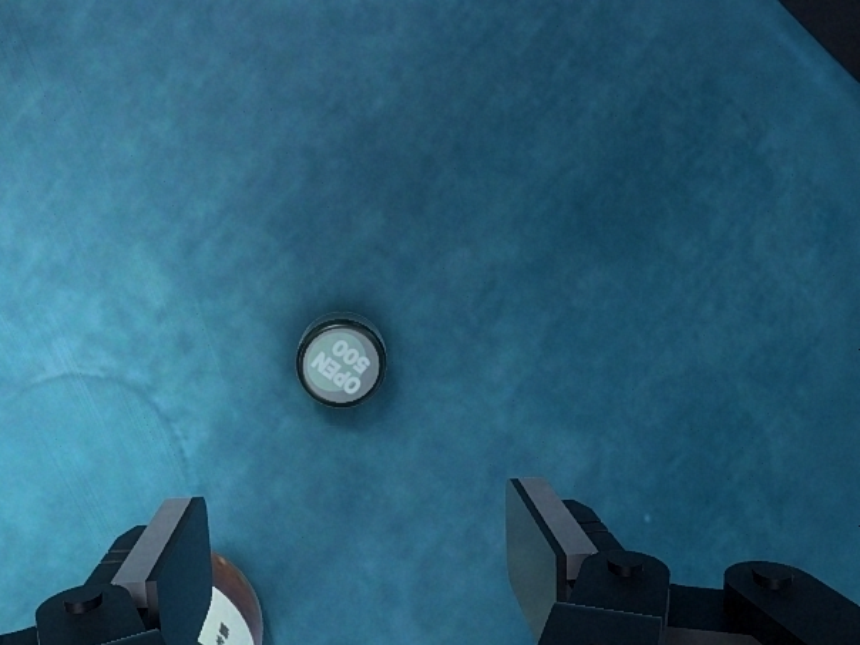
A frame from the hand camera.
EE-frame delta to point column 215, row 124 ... 4.4 centimeters left / 8.8 centimeters up / 12.4 centimeters forward.
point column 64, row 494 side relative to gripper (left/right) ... Left.
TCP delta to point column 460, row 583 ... 3.8 centimeters right / 7.5 centimeters down / 12.7 centimeters forward.
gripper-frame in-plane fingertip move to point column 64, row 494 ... 10.1 centimeters left / 3.6 centimeters down.
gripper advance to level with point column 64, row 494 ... 12.5 centimeters.
